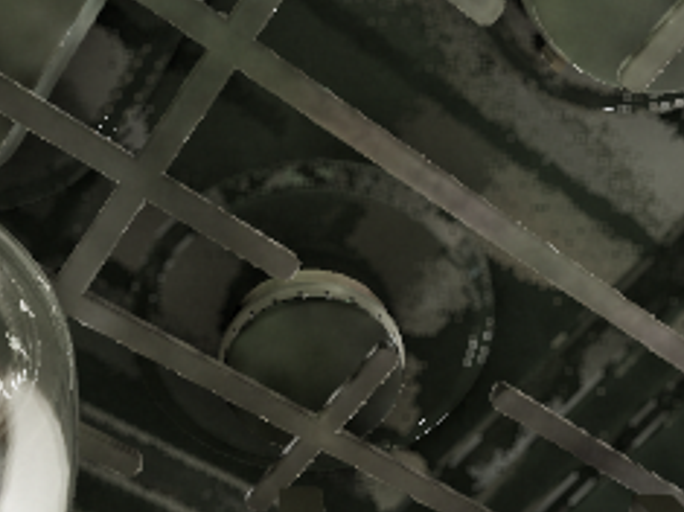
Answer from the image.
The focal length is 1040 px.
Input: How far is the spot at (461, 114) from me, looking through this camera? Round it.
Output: 0.39 m.
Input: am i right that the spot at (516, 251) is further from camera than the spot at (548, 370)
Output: No.
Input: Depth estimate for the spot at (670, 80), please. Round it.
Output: 0.36 m.
